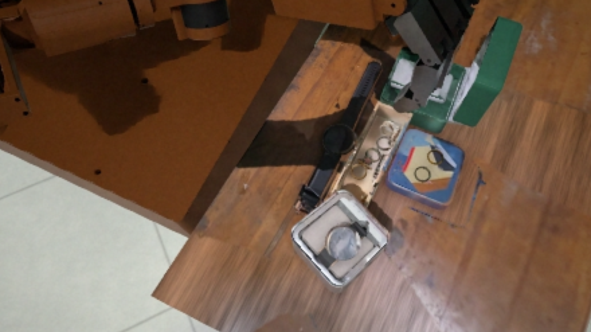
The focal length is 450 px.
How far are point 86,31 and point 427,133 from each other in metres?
0.447

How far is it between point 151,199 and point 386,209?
37.0cm

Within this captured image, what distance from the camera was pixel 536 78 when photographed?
26.00 inches

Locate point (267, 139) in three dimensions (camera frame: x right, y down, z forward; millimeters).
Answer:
(-38, -38, 643)

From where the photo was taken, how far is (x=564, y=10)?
2.313 ft

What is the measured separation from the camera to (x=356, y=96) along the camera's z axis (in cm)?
65.9

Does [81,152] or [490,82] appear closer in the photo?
[490,82]

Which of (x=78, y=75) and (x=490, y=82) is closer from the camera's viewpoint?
(x=490, y=82)

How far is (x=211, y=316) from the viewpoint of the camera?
558 millimetres

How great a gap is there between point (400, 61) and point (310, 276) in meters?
0.322

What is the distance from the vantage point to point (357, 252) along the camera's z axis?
50.9cm

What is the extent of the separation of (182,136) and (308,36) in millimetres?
352

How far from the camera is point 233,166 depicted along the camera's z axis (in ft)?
2.707

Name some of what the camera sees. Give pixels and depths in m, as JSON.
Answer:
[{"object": "open watch tin", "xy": [366, 222], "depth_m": 0.540}, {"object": "green box", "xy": [469, 109], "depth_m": 0.546}, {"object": "watch holder", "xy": [319, 234], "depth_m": 0.531}, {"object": "patterned tin", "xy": [399, 176], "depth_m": 0.589}, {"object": "ring box", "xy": [368, 187], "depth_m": 0.604}, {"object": "black smartwatch", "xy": [345, 137], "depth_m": 0.624}]

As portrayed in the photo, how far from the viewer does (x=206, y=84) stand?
0.798 meters

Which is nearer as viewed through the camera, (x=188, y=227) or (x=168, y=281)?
(x=168, y=281)

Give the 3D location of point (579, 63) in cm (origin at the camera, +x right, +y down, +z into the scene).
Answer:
(43.6, -15.7, 66.7)

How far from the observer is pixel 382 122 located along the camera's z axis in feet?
2.098
